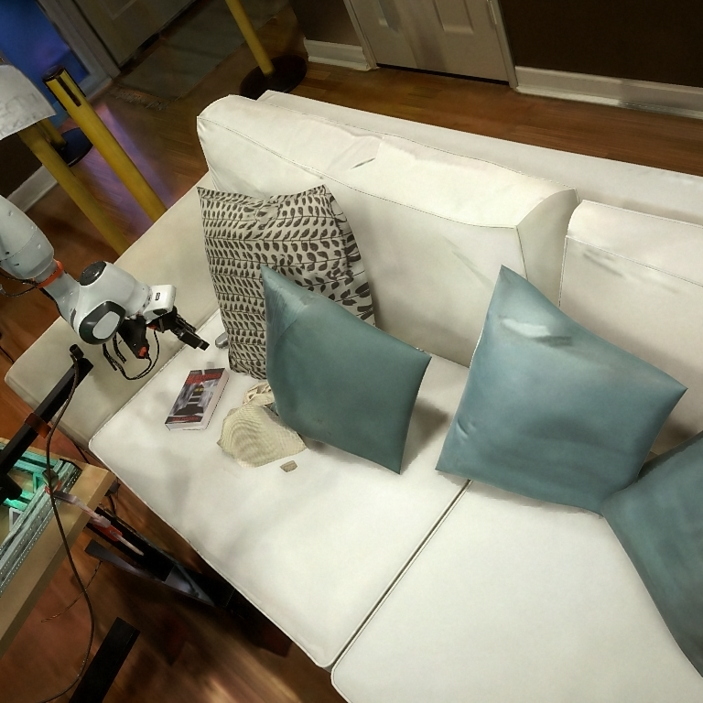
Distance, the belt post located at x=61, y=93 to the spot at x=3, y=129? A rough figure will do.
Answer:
~0.4 metres
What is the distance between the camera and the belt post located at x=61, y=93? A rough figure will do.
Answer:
It's roughly 2.1 metres from the lens.
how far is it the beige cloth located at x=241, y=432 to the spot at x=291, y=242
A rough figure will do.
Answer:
Somewhere around 0.4 metres.
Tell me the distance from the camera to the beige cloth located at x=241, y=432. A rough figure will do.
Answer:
Its depth is about 1.7 metres.
